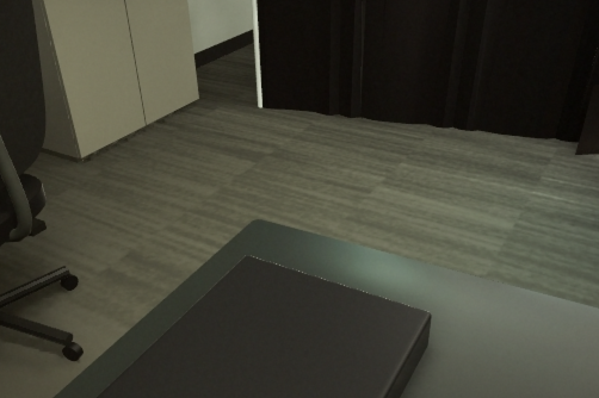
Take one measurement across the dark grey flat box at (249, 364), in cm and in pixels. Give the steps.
Actual span: about 32.2 cm
Endpoints: (130, 364), (417, 364)
Apparent span = 417 - 130 = 287 px
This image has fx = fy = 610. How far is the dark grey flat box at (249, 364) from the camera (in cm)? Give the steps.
Distance from the camera = focal length * actual span / apparent span = 610 * 32.2 / 287 = 68.4 cm
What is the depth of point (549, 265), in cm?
213.6
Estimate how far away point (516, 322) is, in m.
0.79
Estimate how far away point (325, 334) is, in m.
0.70
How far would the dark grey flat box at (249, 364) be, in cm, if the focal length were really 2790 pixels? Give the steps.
Distance from the camera = focal length * actual span / apparent span = 2790 * 32.2 / 287 = 313.0 cm
